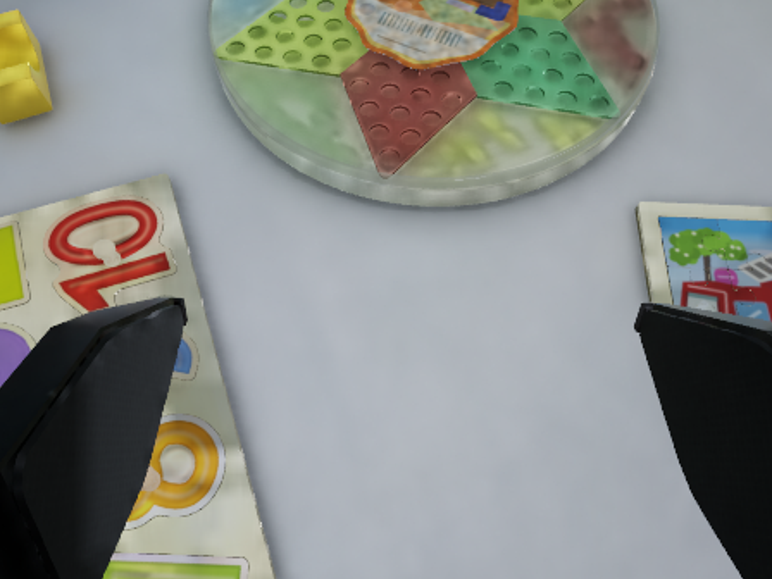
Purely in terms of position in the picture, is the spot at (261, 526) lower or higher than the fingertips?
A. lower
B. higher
A. lower
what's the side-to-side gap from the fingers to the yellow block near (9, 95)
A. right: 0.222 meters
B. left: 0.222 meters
B. left: 0.222 meters
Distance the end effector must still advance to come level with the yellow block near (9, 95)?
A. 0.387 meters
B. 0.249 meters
B. 0.249 meters
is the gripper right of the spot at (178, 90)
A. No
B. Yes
B. Yes
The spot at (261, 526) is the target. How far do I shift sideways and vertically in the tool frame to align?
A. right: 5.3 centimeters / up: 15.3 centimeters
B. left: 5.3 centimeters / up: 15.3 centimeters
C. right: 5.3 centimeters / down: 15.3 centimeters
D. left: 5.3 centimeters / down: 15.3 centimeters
D. left: 5.3 centimeters / down: 15.3 centimeters
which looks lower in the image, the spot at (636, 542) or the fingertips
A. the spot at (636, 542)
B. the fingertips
A. the spot at (636, 542)
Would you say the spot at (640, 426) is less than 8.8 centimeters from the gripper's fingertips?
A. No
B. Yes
A. No
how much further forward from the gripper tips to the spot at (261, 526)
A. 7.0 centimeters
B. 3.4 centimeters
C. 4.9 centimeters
A. 7.0 centimeters
